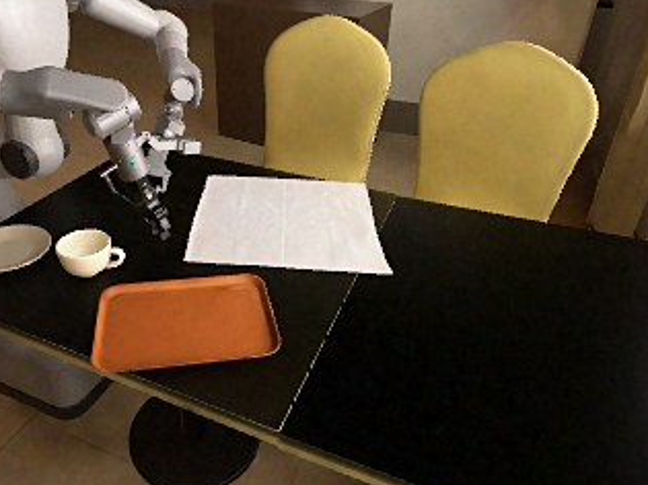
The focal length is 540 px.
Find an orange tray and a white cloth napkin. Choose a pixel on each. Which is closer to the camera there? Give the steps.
Orange tray: pixel (171, 323), depth ≈ 94.3 cm
White cloth napkin: pixel (260, 204), depth ≈ 132.6 cm
Compare the depths: 94.3 < 132.6
Answer: orange tray
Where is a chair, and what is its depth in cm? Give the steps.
Pixel: (311, 126)
Edges: (265, 85), (382, 108)
Size in pixels = √((382 - 265)² + (108 - 85)²) = 119 px
Physical size ≈ 43.0 cm
Distance from the camera = focal length · physical size / size in pixels = 540 · 43.0 / 119 = 195.1 cm
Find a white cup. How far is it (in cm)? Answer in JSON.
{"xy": [77, 245], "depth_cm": 109.2}
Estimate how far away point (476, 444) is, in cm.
73.3
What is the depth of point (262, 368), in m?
0.857
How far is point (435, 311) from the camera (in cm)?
98.1
